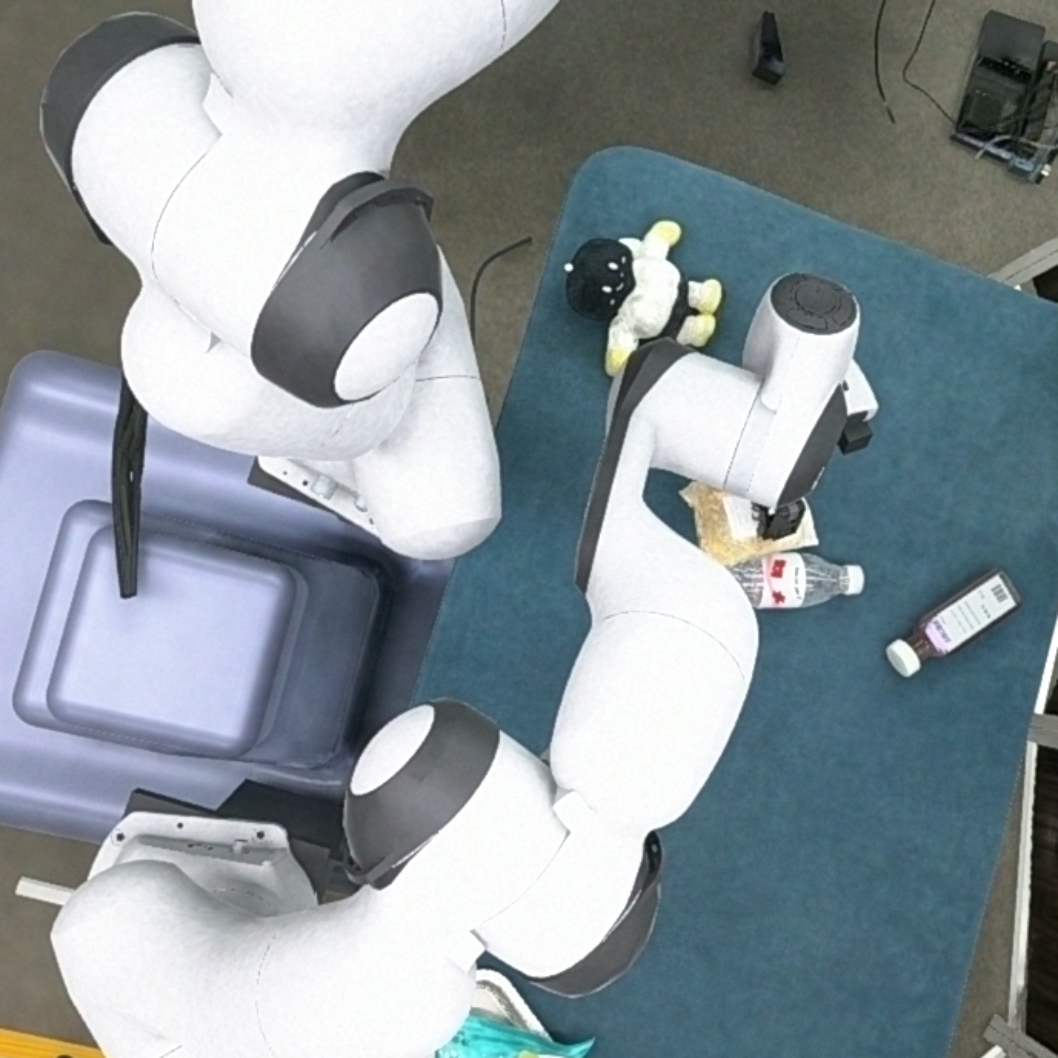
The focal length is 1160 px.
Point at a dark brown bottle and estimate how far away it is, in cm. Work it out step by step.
Position in the image: (995, 598)
Endpoints: (913, 651), (1011, 583)
Span in pixels = sqrt((1011 - 913)^2 + (651 - 583)^2) = 119 px
True span ≈ 14.1 cm
Depth = focal length * true span / span in pixels = 1160 * 14.1 / 119 = 137.4 cm
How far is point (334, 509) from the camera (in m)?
1.203
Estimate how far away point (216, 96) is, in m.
0.520
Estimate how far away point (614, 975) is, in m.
0.718
